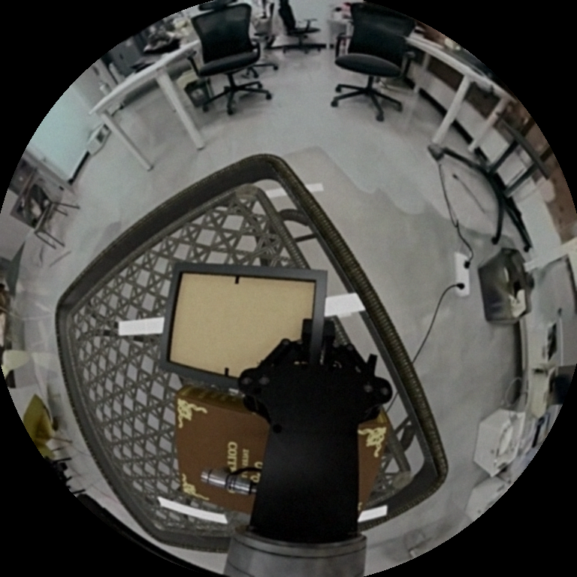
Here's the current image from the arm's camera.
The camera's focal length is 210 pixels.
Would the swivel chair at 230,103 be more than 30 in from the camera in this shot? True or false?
true
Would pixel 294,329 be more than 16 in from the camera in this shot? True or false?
false
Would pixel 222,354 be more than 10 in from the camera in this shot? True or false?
false
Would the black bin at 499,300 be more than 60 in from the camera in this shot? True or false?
false
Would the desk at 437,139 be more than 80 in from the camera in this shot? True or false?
false
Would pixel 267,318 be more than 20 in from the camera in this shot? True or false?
false
